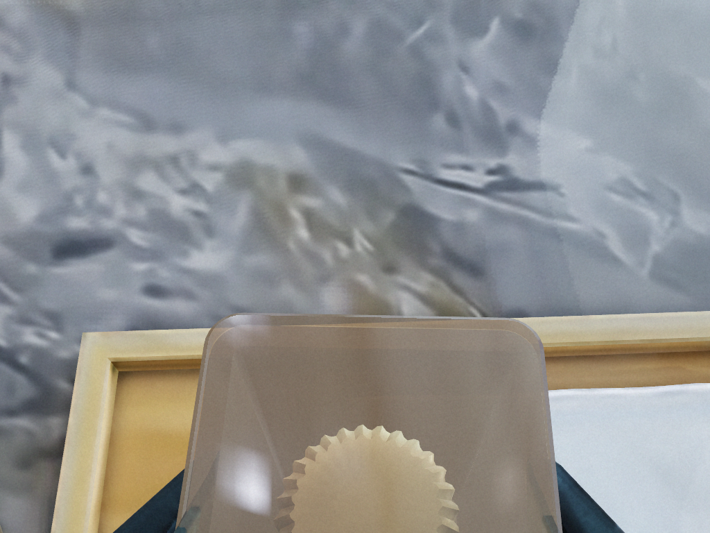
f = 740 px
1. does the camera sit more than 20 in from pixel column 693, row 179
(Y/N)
N
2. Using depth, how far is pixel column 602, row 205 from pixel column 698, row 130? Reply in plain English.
In the real scene, pixel column 602, row 205 and pixel column 698, row 130 are separated by 2.1 in, point to point.
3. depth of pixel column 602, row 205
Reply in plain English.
Seen from the camera, pixel column 602, row 205 lies at a depth of 10.4 in.
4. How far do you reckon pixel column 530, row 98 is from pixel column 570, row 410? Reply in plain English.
The straight-line distance between pixel column 530, row 98 and pixel column 570, row 410 is 5.4 in.
